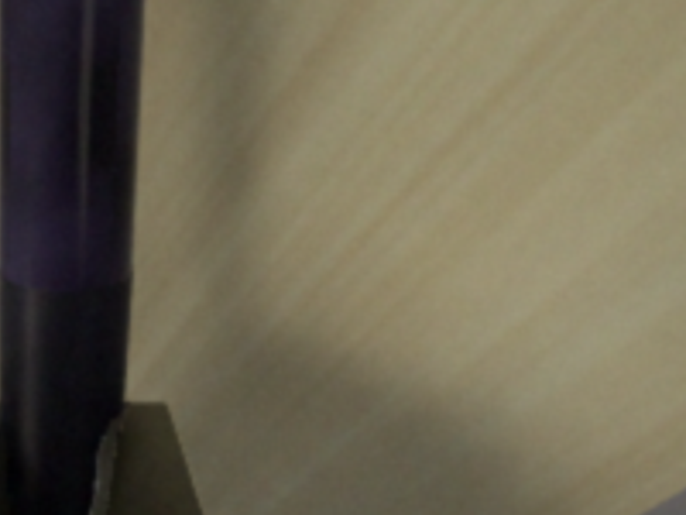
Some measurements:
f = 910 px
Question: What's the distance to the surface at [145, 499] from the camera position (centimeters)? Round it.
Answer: About 7 cm

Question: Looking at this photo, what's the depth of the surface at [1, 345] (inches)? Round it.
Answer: About 3 in

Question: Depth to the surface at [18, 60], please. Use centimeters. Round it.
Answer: About 7 cm

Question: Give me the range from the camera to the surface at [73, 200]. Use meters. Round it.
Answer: About 0.07 m

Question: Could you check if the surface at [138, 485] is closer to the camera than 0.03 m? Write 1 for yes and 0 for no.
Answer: 0

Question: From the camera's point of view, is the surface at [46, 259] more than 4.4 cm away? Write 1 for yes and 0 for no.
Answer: 1

